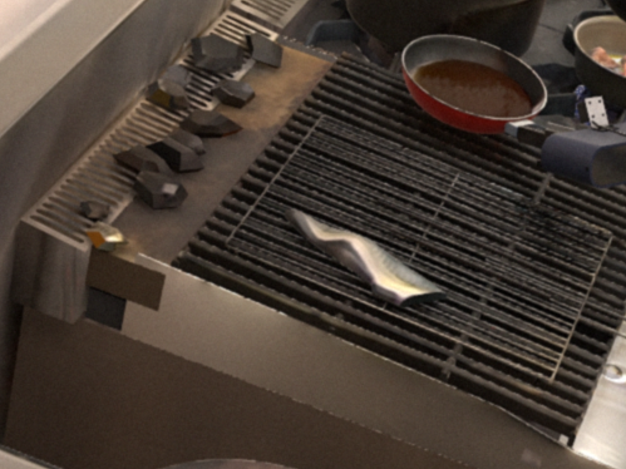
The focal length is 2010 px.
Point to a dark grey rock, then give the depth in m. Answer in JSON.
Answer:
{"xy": [261, 48], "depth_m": 2.563}

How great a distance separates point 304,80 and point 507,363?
23.20 inches

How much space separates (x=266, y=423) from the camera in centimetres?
218.1

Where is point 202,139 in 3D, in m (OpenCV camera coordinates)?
(-0.131, -0.112, 2.377)

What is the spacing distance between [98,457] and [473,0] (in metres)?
0.766

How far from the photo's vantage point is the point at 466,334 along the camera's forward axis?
2135mm

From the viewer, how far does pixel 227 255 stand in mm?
2157

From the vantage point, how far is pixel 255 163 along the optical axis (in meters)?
2.333

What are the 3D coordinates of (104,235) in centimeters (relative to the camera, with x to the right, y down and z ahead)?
(-22.2, 0.1, 214.6)

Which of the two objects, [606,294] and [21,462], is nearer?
[21,462]

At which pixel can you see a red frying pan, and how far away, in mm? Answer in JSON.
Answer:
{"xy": [443, 70], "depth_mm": 2505}

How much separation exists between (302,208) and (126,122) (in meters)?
0.242

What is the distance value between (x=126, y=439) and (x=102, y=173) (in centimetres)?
30.0

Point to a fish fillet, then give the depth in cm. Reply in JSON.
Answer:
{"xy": [344, 243], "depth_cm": 217.8}

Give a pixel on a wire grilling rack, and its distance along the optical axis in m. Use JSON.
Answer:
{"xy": [508, 271], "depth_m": 2.259}

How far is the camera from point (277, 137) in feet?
7.851

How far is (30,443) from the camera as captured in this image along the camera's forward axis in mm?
2307

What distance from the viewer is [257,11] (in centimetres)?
266.2

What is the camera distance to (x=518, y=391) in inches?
82.96

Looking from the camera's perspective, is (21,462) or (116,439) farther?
(116,439)

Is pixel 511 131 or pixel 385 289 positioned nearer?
pixel 385 289
